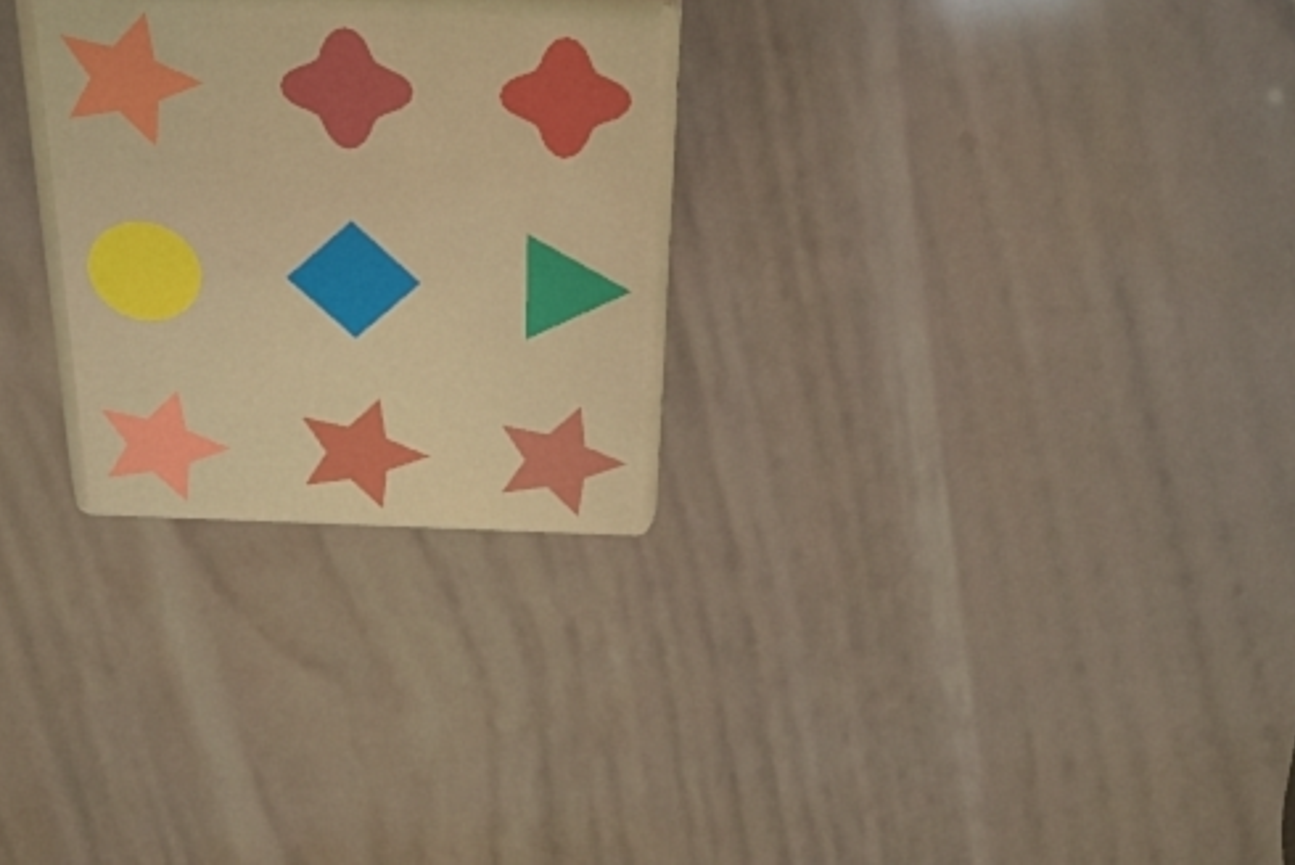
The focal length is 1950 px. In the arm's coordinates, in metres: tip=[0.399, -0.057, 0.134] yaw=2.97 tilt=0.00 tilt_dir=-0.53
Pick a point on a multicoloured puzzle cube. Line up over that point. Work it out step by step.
Multicoloured puzzle cube: pixel (268, 17)
Where the gripper would land: (571, 122)
Error right in the image ≈ -0.025 m
Error up in the image ≈ 0.010 m
Image right, in the arm's axes = (cos(yaw), sin(yaw)) = (cos(2.97), sin(2.97)) = (-0.985, 0.171)
Image up, in the arm's axes = (-sin(yaw), cos(yaw)) = (-0.171, -0.985)
Move = error right · image right + error up · image up = -0.025 · (-0.985, 0.171) + 0.010 · (-0.171, -0.985) = (0.023, -0.014) m
Goal = tip + move = (0.399, -0.057) + (0.023, -0.014) = (0.422, -0.071) m
Distance to move = √(0.023² + (-0.014)²) = 0.027 m
Lined up to begin with (within 0.02 m)? 0.027 ≥ 0.02, so no
